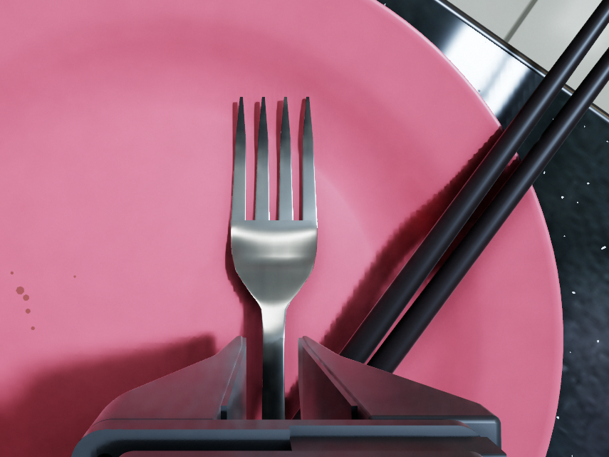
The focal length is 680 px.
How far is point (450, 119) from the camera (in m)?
0.187
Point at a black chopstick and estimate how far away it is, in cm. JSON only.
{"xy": [374, 321], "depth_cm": 18.7}
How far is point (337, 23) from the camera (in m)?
0.187
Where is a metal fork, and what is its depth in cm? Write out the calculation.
Pixel: (280, 252)
Endpoints: (232, 258), (315, 258)
Span in the image = 315 − 232 = 83 px
Real span ≈ 2.4 cm
Depth = focal length × real span ÷ span in the image = 680 × 2.4 ÷ 83 = 19.7 cm
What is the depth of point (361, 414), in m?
0.110
